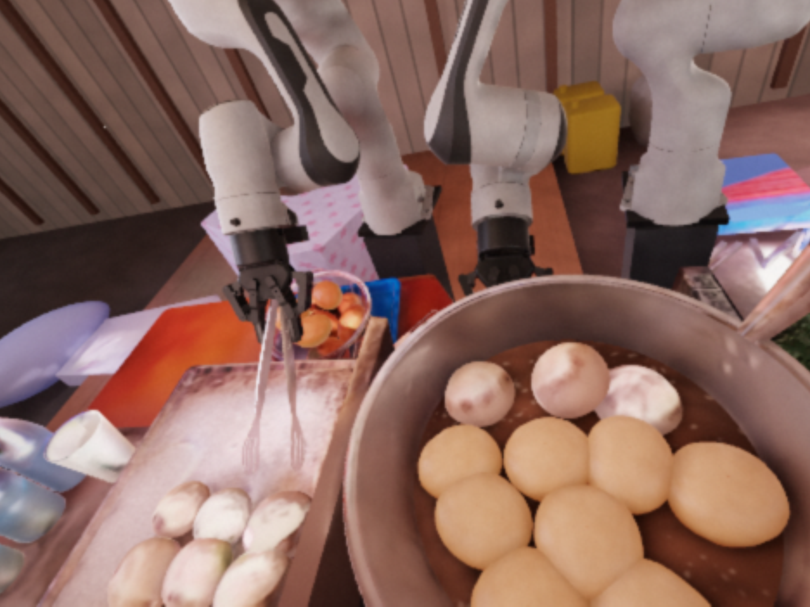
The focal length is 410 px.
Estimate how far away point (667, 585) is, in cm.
26.7
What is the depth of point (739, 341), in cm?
35.9
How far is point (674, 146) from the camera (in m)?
0.70
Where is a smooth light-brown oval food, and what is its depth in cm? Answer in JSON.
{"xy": [712, 481], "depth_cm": 30.1}
